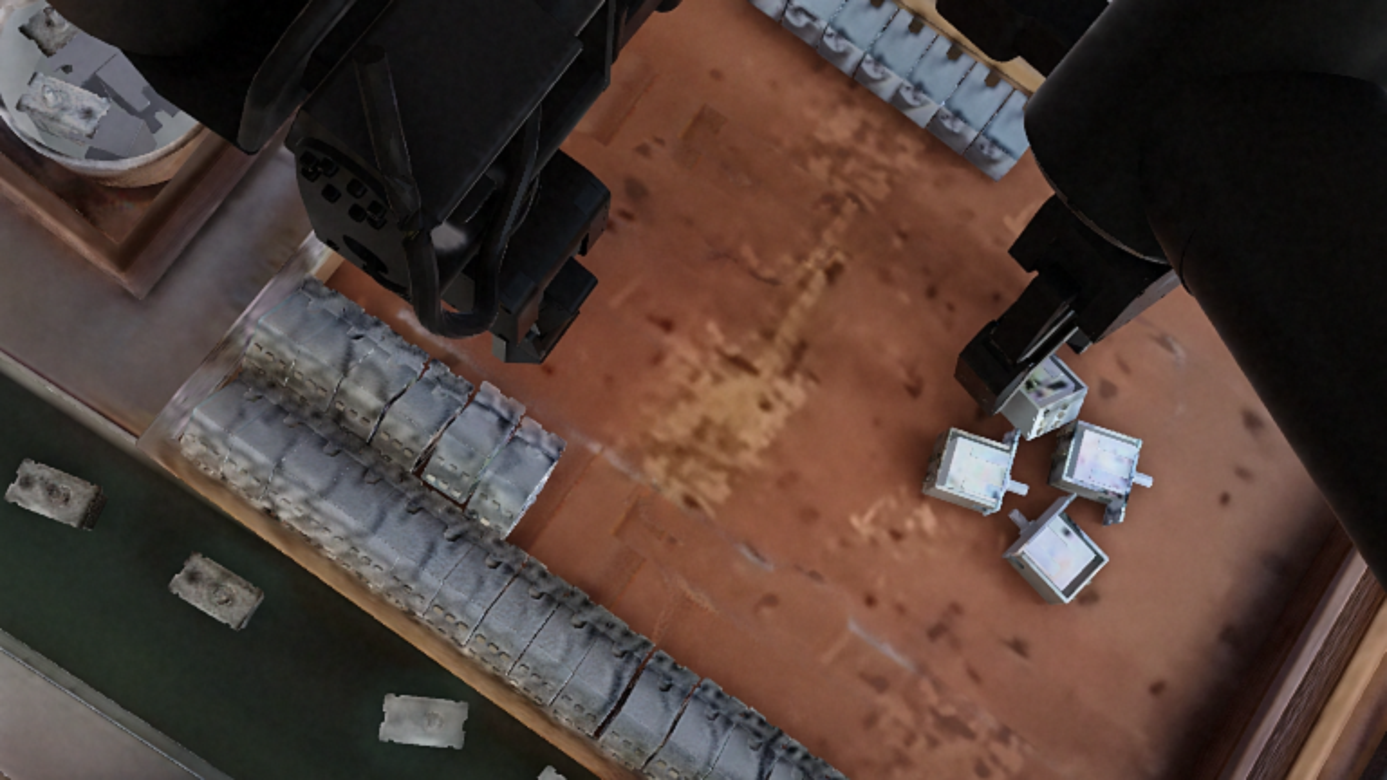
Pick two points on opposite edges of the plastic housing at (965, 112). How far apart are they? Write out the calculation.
True size ≈ 3.7 cm
Edge pixels: (942, 142), (986, 86)
Apparent size = √((986 − 942)² + (142 − 86)²) = 71 px
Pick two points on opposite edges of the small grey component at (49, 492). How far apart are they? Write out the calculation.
True size ≈ 4.4 cm
Edge pixels: (16, 479), (101, 512)
Apparent size = √((101 − 16)² + (512 − 479)²) = 91 px
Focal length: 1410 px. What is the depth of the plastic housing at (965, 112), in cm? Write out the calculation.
Distance = focal length × true size / apparent size = 1410 × 3.7 / 71 = 73.5 cm
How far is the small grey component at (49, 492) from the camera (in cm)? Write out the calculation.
Distance = focal length × true size / apparent size = 1410 × 4.4 / 91 = 68.2 cm
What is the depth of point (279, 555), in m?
0.75
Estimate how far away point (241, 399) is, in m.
0.63
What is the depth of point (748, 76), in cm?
72.0
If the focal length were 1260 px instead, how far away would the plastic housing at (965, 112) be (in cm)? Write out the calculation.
Distance = focal length × true size / apparent size = 1260 × 3.7 / 71 = 65.7 cm
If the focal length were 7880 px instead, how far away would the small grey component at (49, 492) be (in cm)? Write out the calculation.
Distance = focal length × true size / apparent size = 7880 × 4.4 / 91 = 381.0 cm
